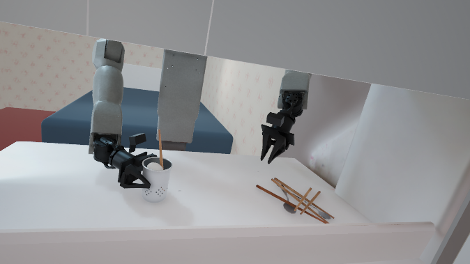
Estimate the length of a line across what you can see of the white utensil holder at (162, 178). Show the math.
Real size: about 12.7 cm
Edge pixels: (156, 202), (157, 156)
Size in pixels = sqrt((157 - 156)^2 + (202 - 156)^2) = 46 px
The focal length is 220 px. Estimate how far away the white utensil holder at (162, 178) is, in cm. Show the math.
Depth = focal length * real size / size in pixels = 220 * 12.7 / 46 = 60.7 cm
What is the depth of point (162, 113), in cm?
99.4
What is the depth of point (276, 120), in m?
0.624
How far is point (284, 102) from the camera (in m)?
0.730
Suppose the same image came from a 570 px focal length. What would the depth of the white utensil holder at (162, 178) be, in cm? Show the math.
Depth = focal length * real size / size in pixels = 570 * 12.7 / 46 = 157.4 cm
